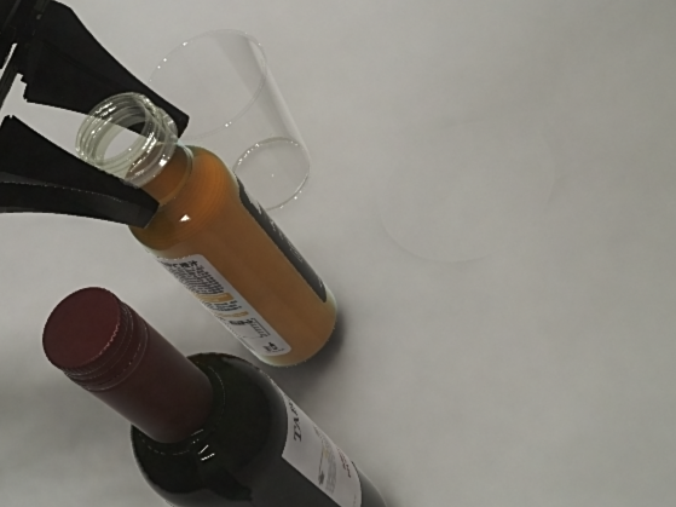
Question: Say how far the orange juice bottle at (195, 196) is from the dark wine bottle at (178, 413). Give it in centimetres.
Answer: 12

Question: Distance of the orange juice bottle at (195, 196) from the lens? Give it in centimetres.
Answer: 46

Question: I need to know if point (589, 381) is closer than 40 cm to the camera. Write 1 for yes and 0 for no.
Answer: 0

Question: Depth of the dark wine bottle at (178, 413) from the viewer? Give it in centimetres.
Answer: 37

Question: How far does the camera sit from point (450, 228)? Give it in centimetres.
Answer: 59

Question: ok so point (577, 396) and point (392, 240), which one is further away from the camera in this shot
Answer: point (392, 240)

Question: Tell me the distance from the camera to point (608, 487). Give it in centimetres.
Answer: 49

